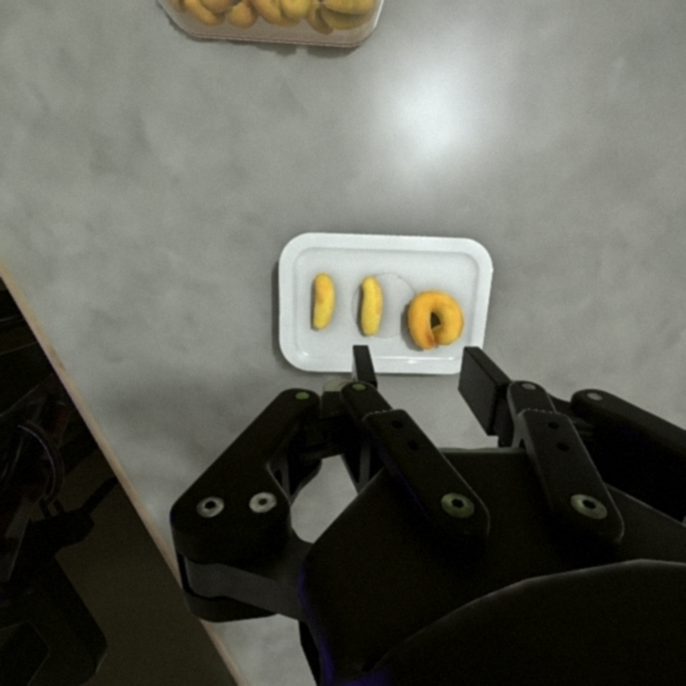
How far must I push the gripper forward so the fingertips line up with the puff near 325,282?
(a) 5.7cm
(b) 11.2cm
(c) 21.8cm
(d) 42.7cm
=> (b) 11.2cm
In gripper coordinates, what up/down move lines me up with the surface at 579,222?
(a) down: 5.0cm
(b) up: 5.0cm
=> (b) up: 5.0cm
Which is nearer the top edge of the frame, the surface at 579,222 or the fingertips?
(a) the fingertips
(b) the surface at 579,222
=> (b) the surface at 579,222
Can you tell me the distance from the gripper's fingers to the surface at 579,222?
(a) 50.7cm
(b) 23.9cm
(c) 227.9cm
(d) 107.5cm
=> (b) 23.9cm
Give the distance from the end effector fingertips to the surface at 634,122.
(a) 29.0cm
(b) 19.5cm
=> (a) 29.0cm
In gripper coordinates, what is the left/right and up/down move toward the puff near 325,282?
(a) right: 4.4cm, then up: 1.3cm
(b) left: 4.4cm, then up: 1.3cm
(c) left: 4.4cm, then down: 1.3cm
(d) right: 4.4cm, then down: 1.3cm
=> (b) left: 4.4cm, then up: 1.3cm
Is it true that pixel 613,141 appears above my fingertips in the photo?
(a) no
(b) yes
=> (b) yes
